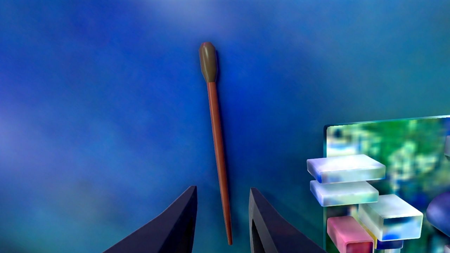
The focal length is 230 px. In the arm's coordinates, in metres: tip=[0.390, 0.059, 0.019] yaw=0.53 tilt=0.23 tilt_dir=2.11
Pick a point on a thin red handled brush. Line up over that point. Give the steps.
Thin red handled brush: at (207, 60)
Going straight down, the gripper lands at: (223, 183)
Offset right in the image ≈ -0.009 m
Offset up in the image ≈ 0.067 m
Image right, in the arm's axes = (cos(yaw), sin(yaw)) = (cos(0.53), sin(0.53)) = (0.863, 0.506)
Image up, in the arm's axes = (-sin(yaw), cos(yaw)) = (-0.506, 0.863)
Move = offset right × image right + offset up × image up = -0.009 × (0.863, 0.506) + 0.067 × (-0.506, 0.863) = (-0.042, 0.053) m
New position = tip + move = (0.390, 0.059) + (-0.042, 0.053) = (0.348, 0.112) m
Distance to move = √((-0.042)² + 0.053²) = 0.068 m
Already lined up (within 0.02 m)? 0.068 ≥ 0.02, so no
